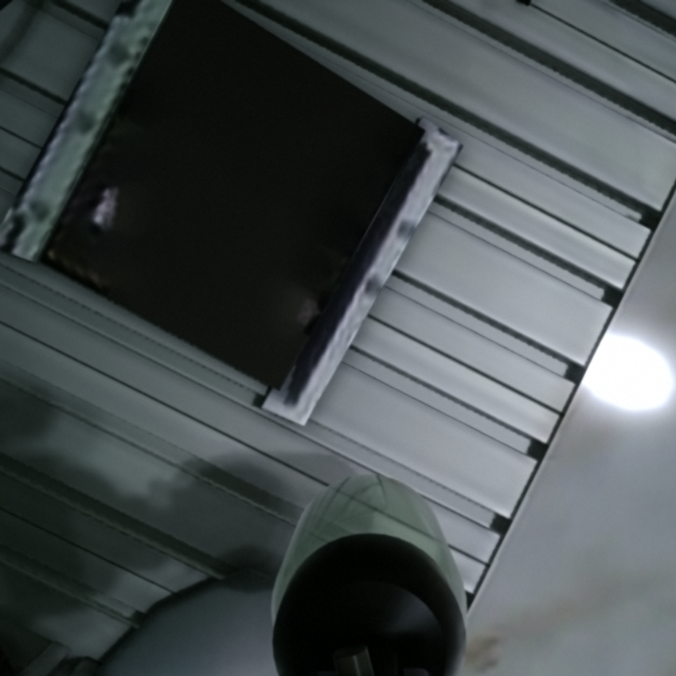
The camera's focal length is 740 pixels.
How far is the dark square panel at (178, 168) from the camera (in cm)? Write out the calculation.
Real size ~ 18.2 cm
Endpoints: (66, 104), (384, 285)
Apparent size = sqrt((384 - 66)**2 + (285 - 104)**2) = 366 px
Distance = focal length * real size / apparent size = 740 * 18.2 / 366 = 36.8 cm
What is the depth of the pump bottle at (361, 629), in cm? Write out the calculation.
Real size ~ 5.7 cm
Endpoints: (273, 633), (465, 625)
Apparent size = sqrt((465 - 273)**2 + (633 - 625)**2) = 192 px
Distance = focal length * real size / apparent size = 740 * 5.7 / 192 = 22.0 cm
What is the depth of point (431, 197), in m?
0.38
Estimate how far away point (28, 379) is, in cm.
40.0
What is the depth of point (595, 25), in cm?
37.6
